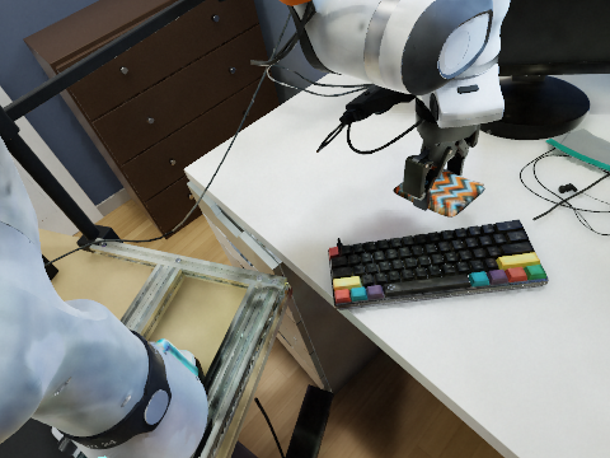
The maximum extent of the black mechanical keyboard @ (395, 276) is roughly 29 centimetres.
From the image, the width of the black mechanical keyboard @ (395, 276) is estimated at 10 centimetres.
